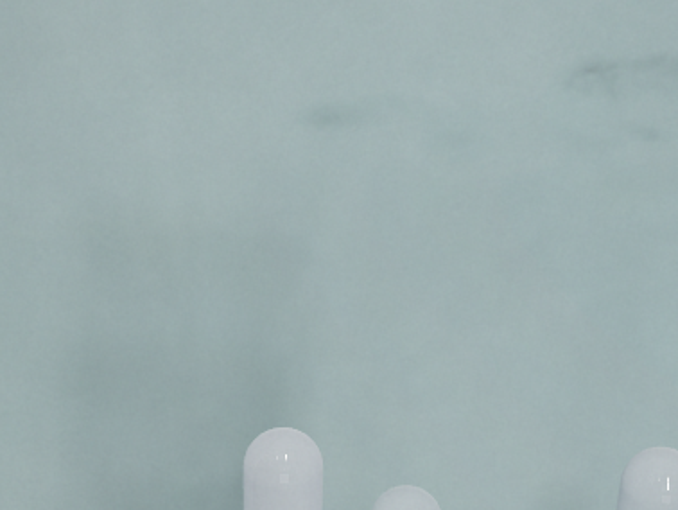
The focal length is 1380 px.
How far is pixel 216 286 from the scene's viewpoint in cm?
28.1

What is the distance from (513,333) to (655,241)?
3.5 cm

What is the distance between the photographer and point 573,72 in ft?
0.861

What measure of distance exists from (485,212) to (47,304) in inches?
3.58

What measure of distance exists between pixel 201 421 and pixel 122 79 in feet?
0.260

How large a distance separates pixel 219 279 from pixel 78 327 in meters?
0.032

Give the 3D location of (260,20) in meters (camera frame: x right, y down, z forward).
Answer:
(-0.014, -0.043, 0.255)

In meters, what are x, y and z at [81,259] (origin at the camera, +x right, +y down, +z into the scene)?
(-0.052, 0.001, 0.277)

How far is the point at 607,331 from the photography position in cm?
29.1

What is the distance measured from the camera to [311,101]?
0.862 ft

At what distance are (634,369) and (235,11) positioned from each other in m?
0.115

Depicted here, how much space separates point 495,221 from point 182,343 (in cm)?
7.0

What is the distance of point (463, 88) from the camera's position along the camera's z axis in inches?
10.36

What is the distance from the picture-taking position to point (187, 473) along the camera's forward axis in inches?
11.95

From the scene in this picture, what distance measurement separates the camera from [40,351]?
0.287 metres

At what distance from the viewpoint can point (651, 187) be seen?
0.275 m

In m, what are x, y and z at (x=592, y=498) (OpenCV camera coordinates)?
(0.058, 0.056, 0.313)

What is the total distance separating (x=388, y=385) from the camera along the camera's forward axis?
295 millimetres
